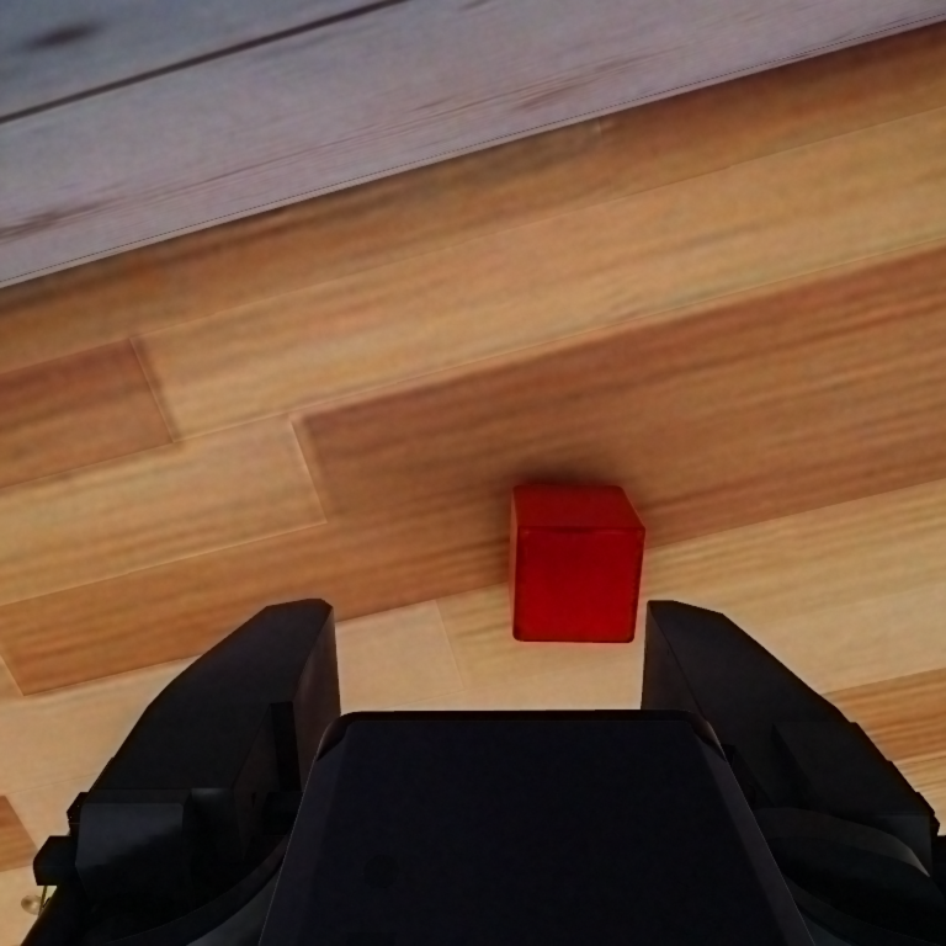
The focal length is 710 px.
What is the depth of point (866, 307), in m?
0.17
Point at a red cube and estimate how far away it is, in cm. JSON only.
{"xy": [568, 599], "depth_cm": 16.5}
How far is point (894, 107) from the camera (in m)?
0.16
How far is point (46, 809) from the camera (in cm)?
22.2
